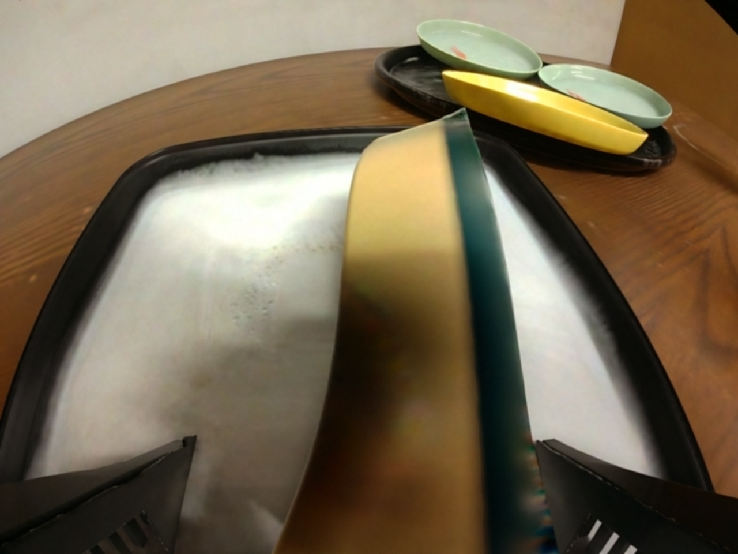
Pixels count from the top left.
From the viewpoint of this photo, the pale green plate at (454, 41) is 17 inches away.
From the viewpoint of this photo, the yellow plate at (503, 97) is 8 inches away.
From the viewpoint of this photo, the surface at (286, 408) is 3 inches away.
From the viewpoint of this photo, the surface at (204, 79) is 15 inches away.
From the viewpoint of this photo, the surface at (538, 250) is 5 inches away.
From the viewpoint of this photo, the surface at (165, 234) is 5 inches away.
